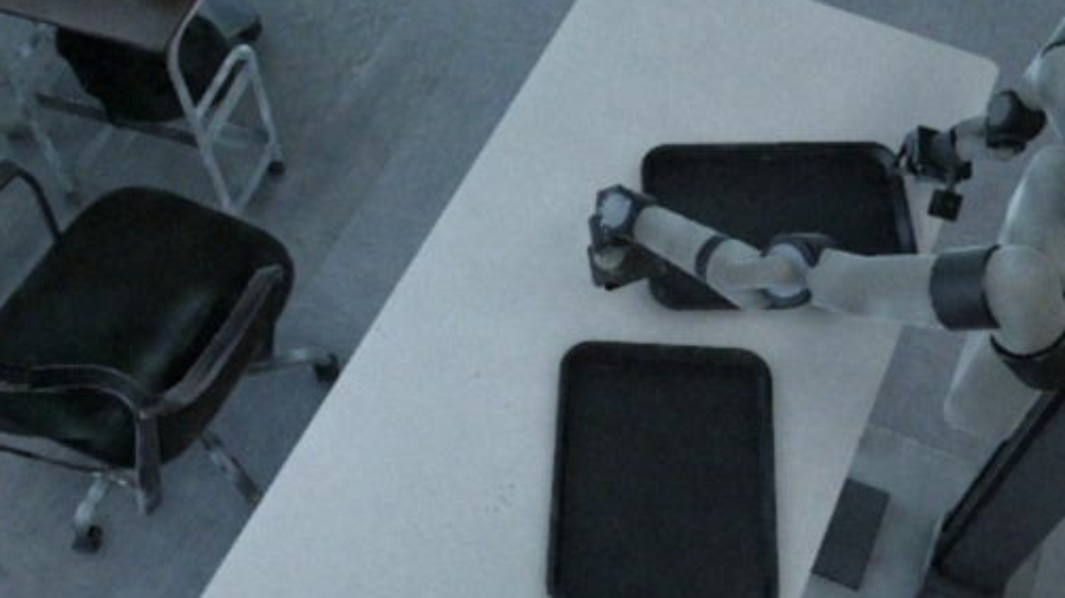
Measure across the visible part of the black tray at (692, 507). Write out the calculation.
Physical size ≈ 30.9 cm
Edges: (551, 477), (776, 489)
Apparent size = sqrt((776 - 551)^2 + (489 - 477)^2) = 225 px
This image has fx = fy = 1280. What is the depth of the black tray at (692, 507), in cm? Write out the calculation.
Distance = focal length * physical size / apparent size = 1280 * 30.9 / 225 = 175.8 cm
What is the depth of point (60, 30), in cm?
250.4
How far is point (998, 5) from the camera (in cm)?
326.8
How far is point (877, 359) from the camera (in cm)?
189.3
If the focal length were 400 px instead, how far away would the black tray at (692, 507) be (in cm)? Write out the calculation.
Distance = focal length * physical size / apparent size = 400 * 30.9 / 225 = 54.9 cm
